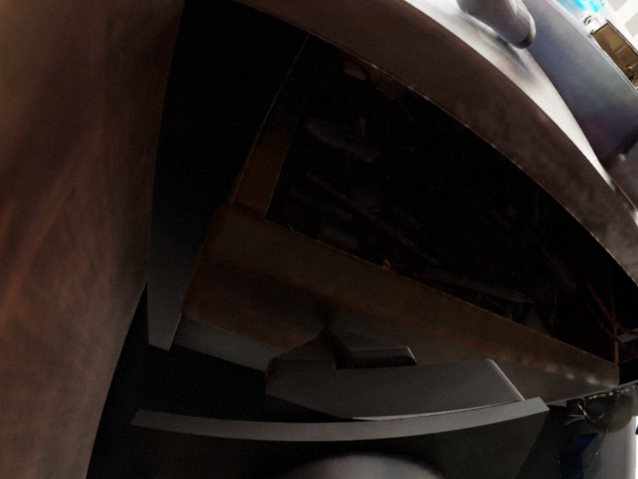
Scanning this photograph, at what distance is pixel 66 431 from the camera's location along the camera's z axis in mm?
292

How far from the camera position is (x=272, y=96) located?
130mm

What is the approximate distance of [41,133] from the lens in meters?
0.12

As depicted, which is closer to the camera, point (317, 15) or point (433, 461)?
point (433, 461)

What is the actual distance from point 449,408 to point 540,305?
1.060ft

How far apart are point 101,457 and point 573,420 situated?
71.71 inches

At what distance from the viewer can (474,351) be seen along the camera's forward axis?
17.8 centimetres

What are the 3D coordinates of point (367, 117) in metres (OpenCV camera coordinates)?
(0.041, -0.103, 0.279)

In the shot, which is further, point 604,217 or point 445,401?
point 604,217

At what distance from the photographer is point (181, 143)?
15.9cm

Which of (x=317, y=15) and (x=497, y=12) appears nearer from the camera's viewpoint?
(x=317, y=15)

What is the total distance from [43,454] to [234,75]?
369mm

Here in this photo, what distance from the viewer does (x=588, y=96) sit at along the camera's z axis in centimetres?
13.1

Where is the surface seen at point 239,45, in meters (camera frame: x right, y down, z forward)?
(-0.029, -0.072, 0.112)

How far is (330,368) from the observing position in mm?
92

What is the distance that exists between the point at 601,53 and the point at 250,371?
0.79 metres

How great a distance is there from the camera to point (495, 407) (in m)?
0.07
